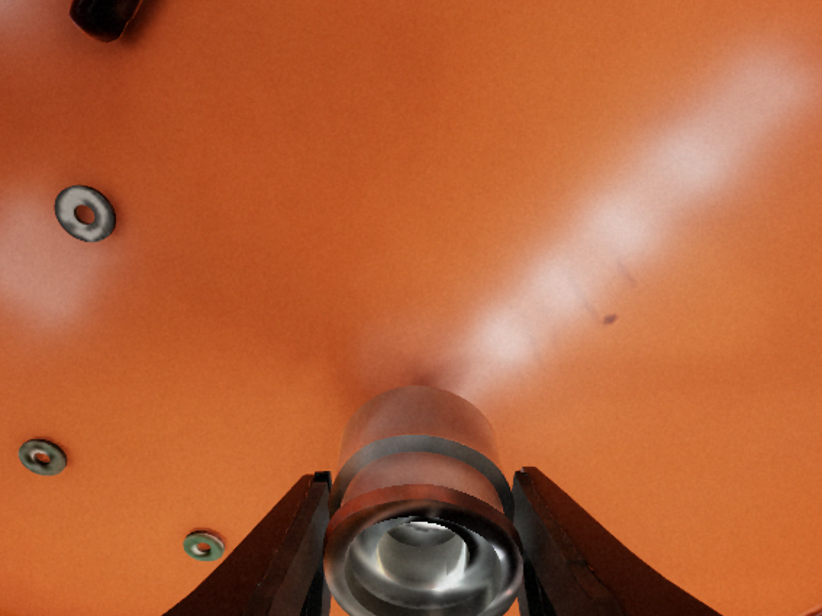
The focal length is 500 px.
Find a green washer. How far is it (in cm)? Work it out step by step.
Location: (196, 551)
Endpoints: (182, 546), (224, 546)
Size in pixels = 224 - 182 = 42 px
Physical size ≈ 1.2 cm
Depth = focal length · physical size / size in pixels = 500 · 1.2 / 42 = 14.3 cm
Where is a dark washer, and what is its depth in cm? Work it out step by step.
Location: (57, 454)
Endpoints: (26, 440), (59, 473)
Size in pixels = √((59 - 26)² + (473 - 440)²) = 47 px
Physical size ≈ 1.2 cm
Depth = focal length · physical size / size in pixels = 500 · 1.2 / 47 = 12.8 cm
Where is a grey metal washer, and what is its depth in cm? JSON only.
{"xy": [77, 197], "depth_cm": 9.8}
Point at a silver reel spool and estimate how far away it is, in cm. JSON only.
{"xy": [412, 467], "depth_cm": 7.9}
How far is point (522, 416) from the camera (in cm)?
12.1
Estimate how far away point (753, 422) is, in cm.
12.2
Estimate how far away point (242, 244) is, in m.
0.10
